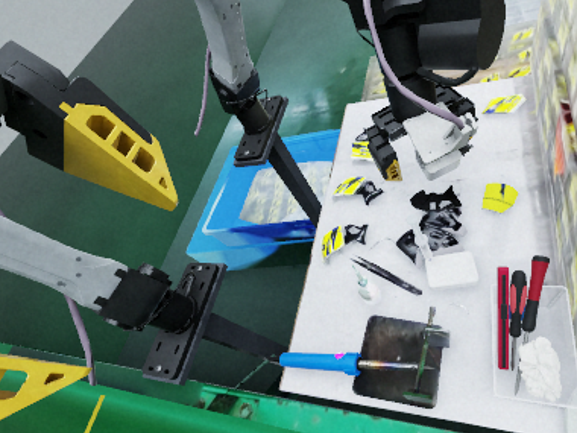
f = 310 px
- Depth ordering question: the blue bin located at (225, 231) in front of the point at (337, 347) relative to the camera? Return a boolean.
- false
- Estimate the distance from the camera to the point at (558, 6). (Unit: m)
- Roughly 0.417 m from the viewpoint.
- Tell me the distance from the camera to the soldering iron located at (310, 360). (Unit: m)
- Roughly 0.399 m.
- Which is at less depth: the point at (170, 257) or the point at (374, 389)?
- The point at (374, 389).
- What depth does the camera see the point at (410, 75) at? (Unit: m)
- Roughly 0.351 m from the viewpoint.
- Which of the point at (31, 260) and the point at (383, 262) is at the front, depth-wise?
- That would be the point at (31, 260).
